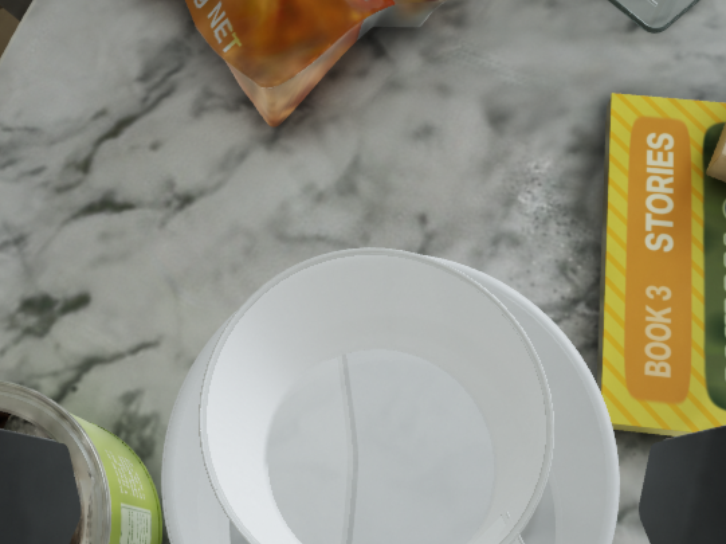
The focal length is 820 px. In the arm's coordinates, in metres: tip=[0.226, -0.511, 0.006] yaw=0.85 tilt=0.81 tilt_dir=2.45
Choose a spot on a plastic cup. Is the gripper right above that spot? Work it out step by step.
Plastic cup: at (408, 508)
Where the gripper would land: (370, 504)
Gap right in the image ~ 0.008 m
Gap up in the image ~ -0.001 m
Image right, in the arm's axes = (cos(yaw), sin(yaw)) = (cos(0.85), sin(0.85)) = (0.660, 0.751)
Image up, in the arm's axes = (-sin(yaw), cos(yaw)) = (-0.751, 0.660)
Move = gap right * image right + gap up * image up = 0.008 * (0.660, 0.751) + (-0.001) * (-0.751, 0.660) = (0.006, 0.005) m
Goal = tip + move = (0.226, -0.511) + (0.006, 0.005) = (0.232, -0.506) m
Length of the move = sqrt(0.006**2 + 0.005**2) = 0.008 m
Lined up (within 0.02 m)? 0.008 < 0.02, so yes
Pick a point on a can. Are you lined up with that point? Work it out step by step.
Can: at (140, 540)
Where the gripper would land: (370, 504)
Gap right in the image ~ -0.075 m
Gap up in the image ~ -0.002 m
Image right, in the arm's axes = (cos(yaw), sin(yaw)) = (cos(0.85), sin(0.85)) = (0.660, 0.751)
Image up, in the arm's axes = (-sin(yaw), cos(yaw)) = (-0.751, 0.660)
Move = gap right * image right + gap up * image up = -0.075 * (0.660, 0.751) + (-0.002) * (-0.751, 0.660) = (-0.048, -0.058) m
Goal = tip + move = (0.226, -0.511) + (-0.048, -0.058) = (0.178, -0.569) m
Length of the move = sqrt((-0.048)**2 + (-0.058)**2) = 0.075 m
Lined up (within 0.02 m)? 0.075 >= 0.02, so no
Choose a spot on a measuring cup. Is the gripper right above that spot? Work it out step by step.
Measuring cup: at (285, 453)
Where the gripper would land: (370, 504)
Gap right in the image ~ -0.016 m
Gap up in the image ~ 0.009 m
Image right, in the arm's axes = (cos(yaw), sin(yaw)) = (cos(0.85), sin(0.85)) = (0.660, 0.751)
Image up, in the arm's axes = (-sin(yaw), cos(yaw)) = (-0.751, 0.660)
Move = gap right * image right + gap up * image up = -0.016 * (0.660, 0.751) + 0.009 * (-0.751, 0.660) = (-0.017, -0.006) m
Goal = tip + move = (0.226, -0.511) + (-0.017, -0.006) = (0.209, -0.517) m
Length of the move = sqrt((-0.017)**2 + (-0.006)**2) = 0.018 m
Lined up (within 0.02 m)? 0.018 < 0.02, so yes
